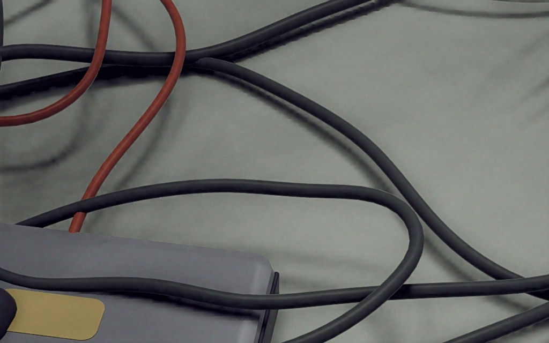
(1) Estimate depth: the spot at pixel (306,166). Measure in centimetres. Digits only.
Solution: 54.5
(2) Of the spot at pixel (5,324) and the spot at pixel (96,157), which is a longer way from the camera?
Solution: spot at pixel (96,157)
(3) checking depth order, the spot at pixel (504,62) or the spot at pixel (109,312) nearer the camera?
Solution: spot at pixel (109,312)
(4) Distance of the spot at pixel (34,101) from the lens (centimetres)? Digits only.
Solution: 57.1
(5) Give the depth of the spot at pixel (424,230) relative to the camera. Measure in centimetres. Digits only.
Solution: 52.2
(6) Distance from the spot at pixel (504,62) to the spot at pixel (424,230) (centimetres)? Digits only.
Solution: 9.2
